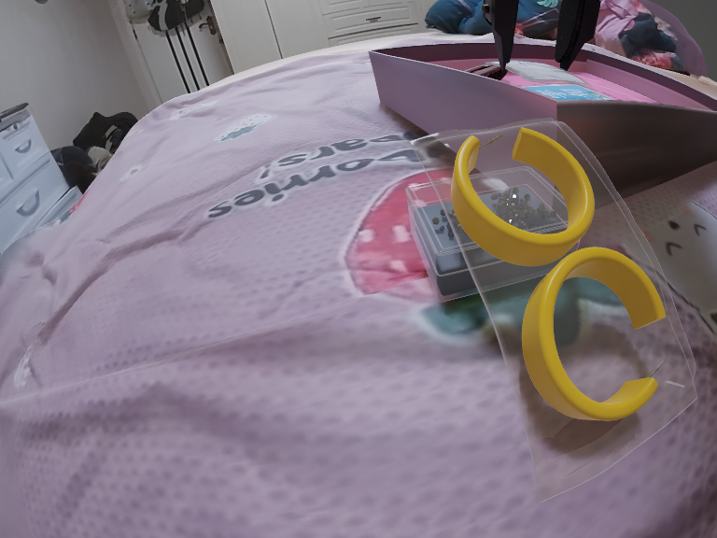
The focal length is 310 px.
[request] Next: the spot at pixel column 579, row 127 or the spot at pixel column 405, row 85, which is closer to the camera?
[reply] the spot at pixel column 579, row 127
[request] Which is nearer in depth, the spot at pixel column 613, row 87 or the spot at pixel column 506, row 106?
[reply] the spot at pixel column 506, row 106
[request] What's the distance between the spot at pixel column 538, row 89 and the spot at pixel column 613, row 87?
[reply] 136 millimeters
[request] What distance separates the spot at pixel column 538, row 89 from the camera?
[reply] 222 millimeters
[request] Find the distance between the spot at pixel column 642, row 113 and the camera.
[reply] 76 millimeters
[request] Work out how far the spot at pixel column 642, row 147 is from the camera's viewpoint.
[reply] 89 millimeters
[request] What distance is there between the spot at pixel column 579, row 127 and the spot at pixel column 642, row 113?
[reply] 42 millimeters
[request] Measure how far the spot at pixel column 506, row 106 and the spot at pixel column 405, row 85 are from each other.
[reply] 115 millimeters
